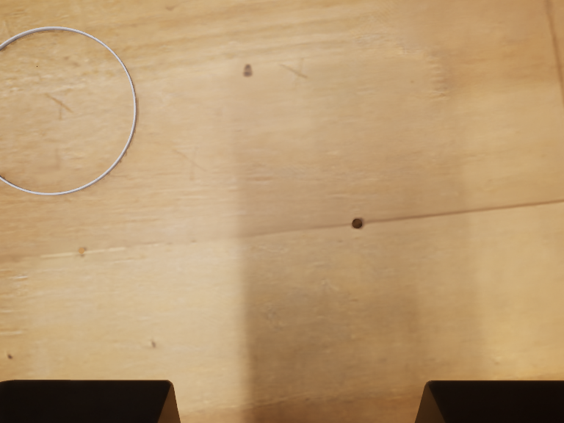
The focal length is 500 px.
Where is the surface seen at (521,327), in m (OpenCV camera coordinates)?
(0.108, 0.053, 0.228)

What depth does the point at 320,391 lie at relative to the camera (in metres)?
0.228

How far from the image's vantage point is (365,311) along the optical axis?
22.9 cm

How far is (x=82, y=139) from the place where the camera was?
0.235 metres

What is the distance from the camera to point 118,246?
232mm

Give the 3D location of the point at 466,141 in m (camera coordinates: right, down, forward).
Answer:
(0.085, -0.032, 0.233)

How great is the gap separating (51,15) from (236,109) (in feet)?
0.323

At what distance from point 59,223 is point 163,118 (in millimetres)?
68

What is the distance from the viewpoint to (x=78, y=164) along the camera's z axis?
235mm

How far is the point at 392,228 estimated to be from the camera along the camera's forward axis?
0.758ft

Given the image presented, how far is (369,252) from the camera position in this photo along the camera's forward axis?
231 mm

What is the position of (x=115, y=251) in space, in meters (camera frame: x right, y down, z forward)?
(-0.076, 0.018, 0.232)

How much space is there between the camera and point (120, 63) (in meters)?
0.234

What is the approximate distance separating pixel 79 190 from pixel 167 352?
85mm

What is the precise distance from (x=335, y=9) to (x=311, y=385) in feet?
0.570

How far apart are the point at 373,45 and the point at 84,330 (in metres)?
0.187

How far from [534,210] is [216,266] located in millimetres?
148

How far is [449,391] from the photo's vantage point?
5.0 centimetres
